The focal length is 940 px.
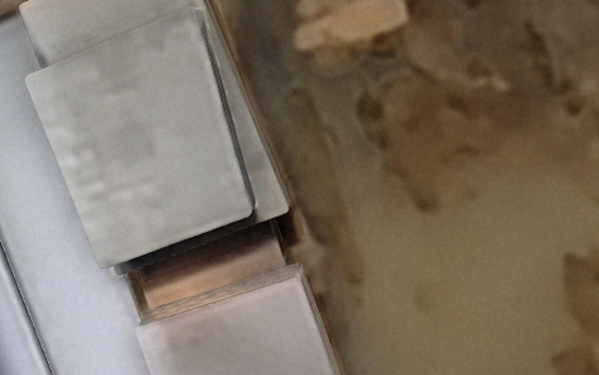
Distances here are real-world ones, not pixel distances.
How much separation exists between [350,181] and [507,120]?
5.2 cm

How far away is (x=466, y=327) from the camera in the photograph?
298 millimetres

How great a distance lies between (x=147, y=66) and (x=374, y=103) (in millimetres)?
79

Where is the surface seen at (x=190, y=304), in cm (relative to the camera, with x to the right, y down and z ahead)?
(-3.1, 3.4, 27.1)

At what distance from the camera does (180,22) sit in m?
0.237

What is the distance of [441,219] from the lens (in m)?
0.293

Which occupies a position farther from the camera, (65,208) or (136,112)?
(65,208)

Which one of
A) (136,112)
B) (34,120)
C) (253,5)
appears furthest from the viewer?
(253,5)

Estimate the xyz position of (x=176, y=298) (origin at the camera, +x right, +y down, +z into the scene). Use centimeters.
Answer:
(-3.7, 3.3, 28.3)

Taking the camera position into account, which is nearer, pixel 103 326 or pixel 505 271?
pixel 103 326

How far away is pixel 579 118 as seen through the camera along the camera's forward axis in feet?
0.938

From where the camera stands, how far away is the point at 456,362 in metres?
0.300

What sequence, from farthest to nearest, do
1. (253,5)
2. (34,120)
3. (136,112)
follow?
(253,5) > (34,120) > (136,112)

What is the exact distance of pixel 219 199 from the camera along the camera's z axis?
0.800 ft

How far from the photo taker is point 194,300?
0.275 metres

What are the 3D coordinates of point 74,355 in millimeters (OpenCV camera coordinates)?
(-65, 49, 274)

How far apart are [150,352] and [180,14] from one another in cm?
9.6

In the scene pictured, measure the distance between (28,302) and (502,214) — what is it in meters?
0.145

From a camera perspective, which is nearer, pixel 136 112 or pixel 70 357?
pixel 136 112

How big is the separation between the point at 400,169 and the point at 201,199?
74 mm

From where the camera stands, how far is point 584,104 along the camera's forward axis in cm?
28.5

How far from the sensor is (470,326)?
29.8 cm

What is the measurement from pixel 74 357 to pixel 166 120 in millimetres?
80
